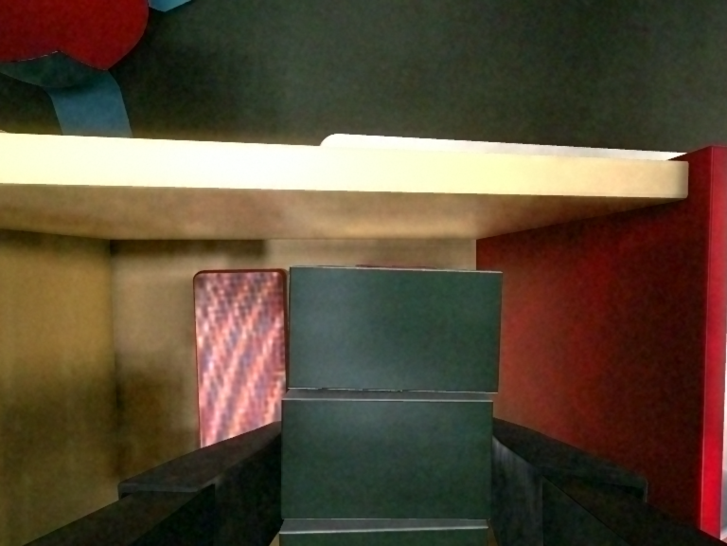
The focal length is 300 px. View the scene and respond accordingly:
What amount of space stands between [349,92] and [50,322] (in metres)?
0.130

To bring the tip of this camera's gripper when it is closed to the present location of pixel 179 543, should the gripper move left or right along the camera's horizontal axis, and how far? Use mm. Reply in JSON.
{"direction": "left", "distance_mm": 28}

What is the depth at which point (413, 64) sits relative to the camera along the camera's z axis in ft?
0.433

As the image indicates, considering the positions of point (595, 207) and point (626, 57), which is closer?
point (595, 207)

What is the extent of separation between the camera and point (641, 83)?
0.135m

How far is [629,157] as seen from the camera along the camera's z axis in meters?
0.130

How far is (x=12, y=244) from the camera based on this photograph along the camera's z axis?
0.285ft

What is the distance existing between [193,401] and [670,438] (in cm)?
13.8

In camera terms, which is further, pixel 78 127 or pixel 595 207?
pixel 78 127

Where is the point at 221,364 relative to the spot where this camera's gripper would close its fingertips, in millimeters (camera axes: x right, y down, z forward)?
(-45, -15, 19)

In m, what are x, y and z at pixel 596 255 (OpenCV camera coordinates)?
(0.050, -0.004, 0.059)

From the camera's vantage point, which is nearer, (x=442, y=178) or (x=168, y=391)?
(x=442, y=178)

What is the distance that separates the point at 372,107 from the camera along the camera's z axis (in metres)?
0.132

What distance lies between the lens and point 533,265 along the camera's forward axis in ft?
0.267

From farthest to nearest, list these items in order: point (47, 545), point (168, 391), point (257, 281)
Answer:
point (168, 391) → point (257, 281) → point (47, 545)

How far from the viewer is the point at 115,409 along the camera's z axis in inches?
4.68

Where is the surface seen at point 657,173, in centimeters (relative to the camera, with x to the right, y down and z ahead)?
(4.5, -1.5, 4.1)

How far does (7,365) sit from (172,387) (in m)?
0.044

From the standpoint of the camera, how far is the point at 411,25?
0.432 feet

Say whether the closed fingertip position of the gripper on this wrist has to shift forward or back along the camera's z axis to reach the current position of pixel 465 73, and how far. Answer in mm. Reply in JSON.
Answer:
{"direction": "forward", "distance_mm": 62}

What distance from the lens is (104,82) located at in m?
0.126

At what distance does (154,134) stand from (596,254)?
0.159 m

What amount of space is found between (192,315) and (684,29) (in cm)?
26.6

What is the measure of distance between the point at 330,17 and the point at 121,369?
0.163 m

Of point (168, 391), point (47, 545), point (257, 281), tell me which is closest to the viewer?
point (47, 545)

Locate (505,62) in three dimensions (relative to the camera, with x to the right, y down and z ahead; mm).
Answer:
(68, -98, 133)

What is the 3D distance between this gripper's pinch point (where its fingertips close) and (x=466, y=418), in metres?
0.029
